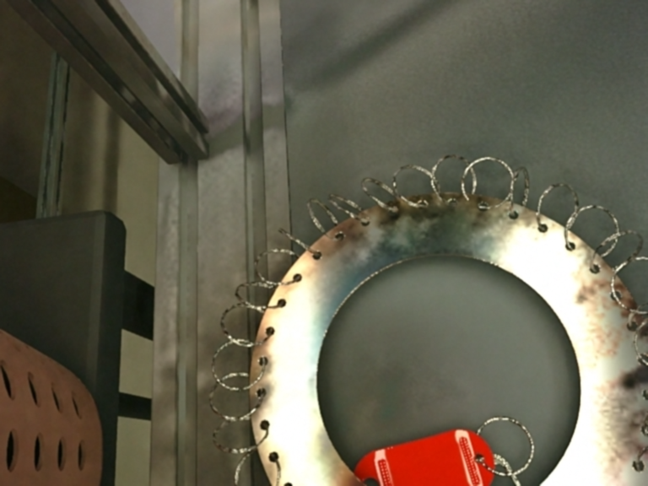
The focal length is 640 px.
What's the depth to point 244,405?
9.6 in
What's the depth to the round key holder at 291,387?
8.9 in
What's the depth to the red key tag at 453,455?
8.5 in
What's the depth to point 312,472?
8.5 in
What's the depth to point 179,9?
12.3 in
